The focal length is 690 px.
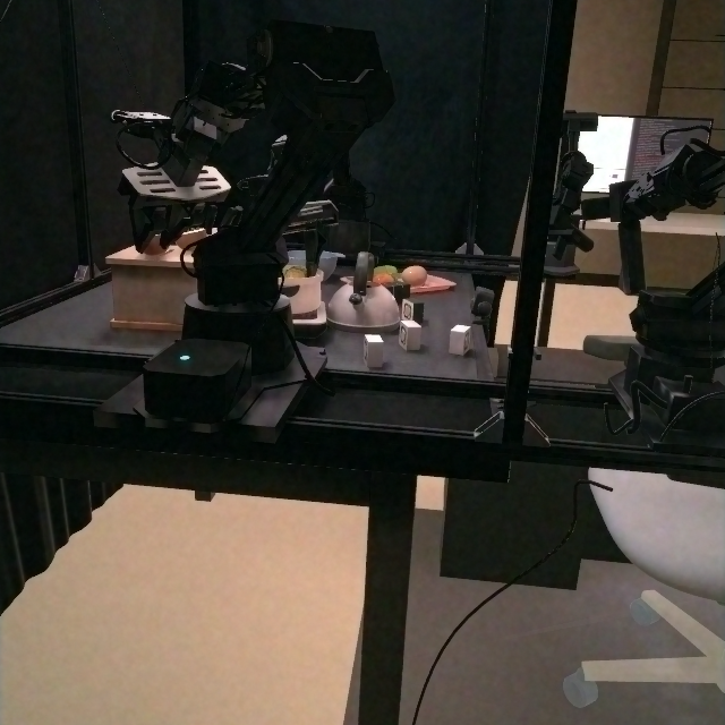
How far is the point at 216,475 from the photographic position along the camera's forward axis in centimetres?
77.5

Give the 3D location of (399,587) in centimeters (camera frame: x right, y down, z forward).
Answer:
(4.1, 25.3, 77.8)

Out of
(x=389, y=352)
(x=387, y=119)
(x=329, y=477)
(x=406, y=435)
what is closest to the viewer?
(x=406, y=435)

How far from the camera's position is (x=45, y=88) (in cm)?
116.8

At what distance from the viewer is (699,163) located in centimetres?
73.6

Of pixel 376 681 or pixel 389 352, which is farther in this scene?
pixel 389 352

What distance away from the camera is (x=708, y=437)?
69.2 cm

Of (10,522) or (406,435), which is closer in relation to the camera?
(406,435)

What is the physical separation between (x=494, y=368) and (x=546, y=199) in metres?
1.124

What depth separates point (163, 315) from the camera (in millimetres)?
1073

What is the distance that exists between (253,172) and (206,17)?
0.389m

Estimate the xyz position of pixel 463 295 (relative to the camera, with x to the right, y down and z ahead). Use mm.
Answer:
(208, -139, 1420)

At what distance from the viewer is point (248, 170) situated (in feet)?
6.026

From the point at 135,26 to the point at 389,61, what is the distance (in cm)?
61.0

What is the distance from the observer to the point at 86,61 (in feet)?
4.241

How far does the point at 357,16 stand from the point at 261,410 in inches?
53.38

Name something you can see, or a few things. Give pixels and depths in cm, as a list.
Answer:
- kettle (349, 315): 110.1 cm
- small white block (369, 351): 93.6 cm

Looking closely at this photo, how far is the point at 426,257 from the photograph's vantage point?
182.8cm
